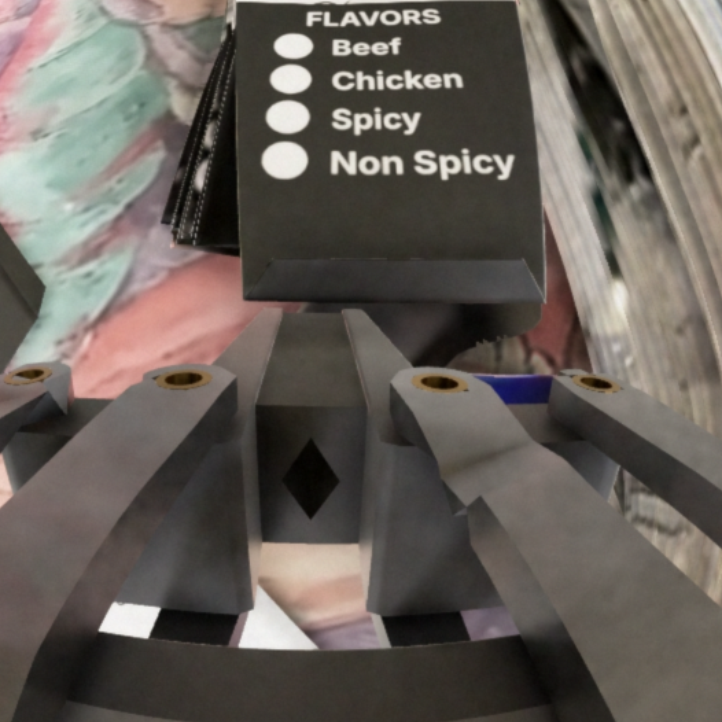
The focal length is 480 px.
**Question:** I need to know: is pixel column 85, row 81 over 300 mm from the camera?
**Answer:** No

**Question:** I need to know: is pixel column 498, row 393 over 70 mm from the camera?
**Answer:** Yes

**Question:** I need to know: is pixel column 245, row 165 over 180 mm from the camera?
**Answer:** No

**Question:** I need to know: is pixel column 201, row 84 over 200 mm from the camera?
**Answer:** No

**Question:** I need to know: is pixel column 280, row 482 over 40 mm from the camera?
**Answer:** Yes

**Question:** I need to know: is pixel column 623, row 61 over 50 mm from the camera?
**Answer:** Yes

